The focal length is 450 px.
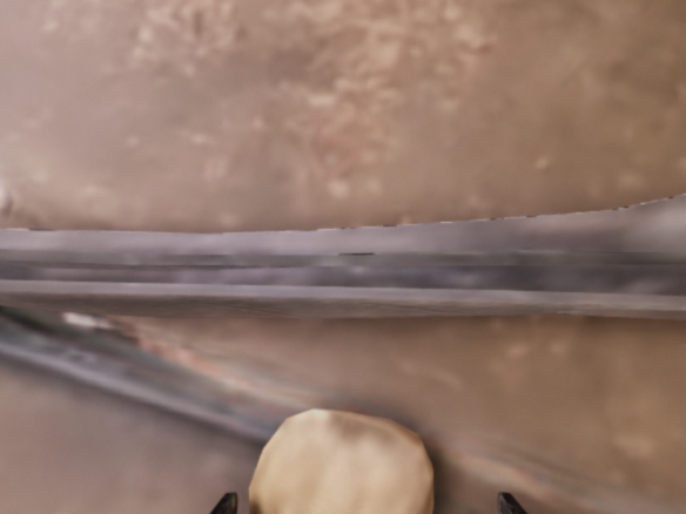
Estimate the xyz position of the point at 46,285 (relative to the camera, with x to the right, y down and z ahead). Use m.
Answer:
(-0.078, 0.008, 0.121)

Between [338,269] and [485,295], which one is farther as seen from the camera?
[338,269]

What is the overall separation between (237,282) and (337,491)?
0.069 meters

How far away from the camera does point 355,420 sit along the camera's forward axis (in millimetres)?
133

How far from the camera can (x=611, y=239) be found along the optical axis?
11.5 cm

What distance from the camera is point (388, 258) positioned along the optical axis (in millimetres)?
118

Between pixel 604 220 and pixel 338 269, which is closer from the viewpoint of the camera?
pixel 604 220

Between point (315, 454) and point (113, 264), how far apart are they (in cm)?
7.8

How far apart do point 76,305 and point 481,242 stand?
11.9 centimetres

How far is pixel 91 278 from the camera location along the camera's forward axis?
0.484ft

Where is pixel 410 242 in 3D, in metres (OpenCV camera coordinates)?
(0.021, -0.005, 0.137)

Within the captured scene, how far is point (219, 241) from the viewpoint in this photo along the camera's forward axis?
148mm

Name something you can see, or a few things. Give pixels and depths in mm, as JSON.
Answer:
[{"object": "long grey panel", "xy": [657, 270], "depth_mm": 118}]

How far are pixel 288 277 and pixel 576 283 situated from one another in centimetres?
8.7

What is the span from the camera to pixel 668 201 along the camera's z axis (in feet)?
0.351

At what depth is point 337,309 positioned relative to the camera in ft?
0.429

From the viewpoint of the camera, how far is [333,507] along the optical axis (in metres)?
0.126
